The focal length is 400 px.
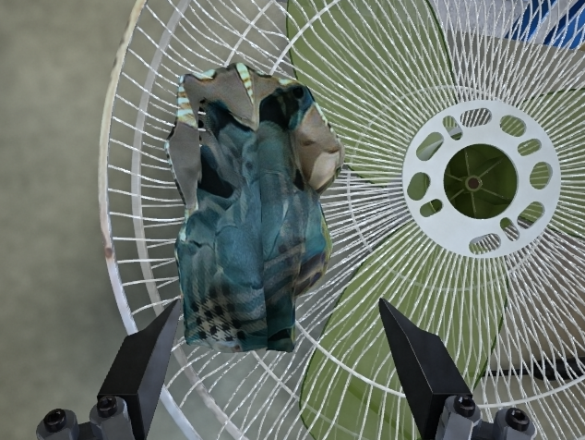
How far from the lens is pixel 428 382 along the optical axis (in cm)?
13.1

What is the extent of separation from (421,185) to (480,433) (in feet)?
0.536

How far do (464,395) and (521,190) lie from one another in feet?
0.554

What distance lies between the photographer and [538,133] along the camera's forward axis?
250 millimetres

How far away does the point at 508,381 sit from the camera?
262 millimetres

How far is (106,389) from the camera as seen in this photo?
4.83 inches

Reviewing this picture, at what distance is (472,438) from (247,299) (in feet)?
0.423

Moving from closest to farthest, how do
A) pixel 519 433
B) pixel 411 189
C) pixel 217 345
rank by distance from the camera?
pixel 519 433 < pixel 217 345 < pixel 411 189

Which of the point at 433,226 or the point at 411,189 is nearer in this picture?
the point at 433,226

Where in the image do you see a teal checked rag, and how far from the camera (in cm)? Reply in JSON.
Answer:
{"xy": [230, 256], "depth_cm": 22.4}

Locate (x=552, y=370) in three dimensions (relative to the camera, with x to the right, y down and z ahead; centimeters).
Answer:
(19.4, 11.2, 32.0)

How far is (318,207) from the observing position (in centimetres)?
24.0

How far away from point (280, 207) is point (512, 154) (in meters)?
0.143

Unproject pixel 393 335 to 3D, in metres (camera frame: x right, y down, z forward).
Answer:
(0.040, 0.045, 0.165)

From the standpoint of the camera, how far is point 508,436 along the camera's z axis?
10.5 cm

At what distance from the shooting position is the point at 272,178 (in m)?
0.237

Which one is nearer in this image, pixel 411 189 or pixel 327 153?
pixel 327 153

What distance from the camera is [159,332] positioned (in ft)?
0.484
